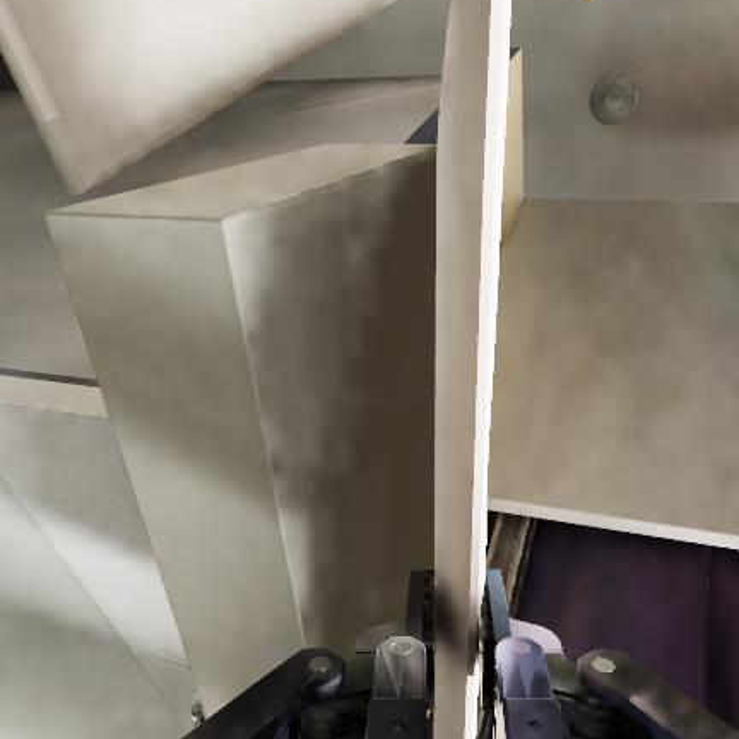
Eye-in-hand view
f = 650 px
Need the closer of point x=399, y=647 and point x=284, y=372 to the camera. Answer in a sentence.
Point x=399, y=647 is closer to the camera.

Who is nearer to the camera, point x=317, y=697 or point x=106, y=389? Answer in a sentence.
Pretty sure it's point x=317, y=697.

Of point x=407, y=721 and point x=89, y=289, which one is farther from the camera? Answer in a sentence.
I'd go with point x=89, y=289.

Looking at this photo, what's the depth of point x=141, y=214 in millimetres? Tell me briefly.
Approximately 190 millimetres.

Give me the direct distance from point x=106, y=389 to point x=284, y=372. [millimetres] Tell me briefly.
About 60 millimetres apart.

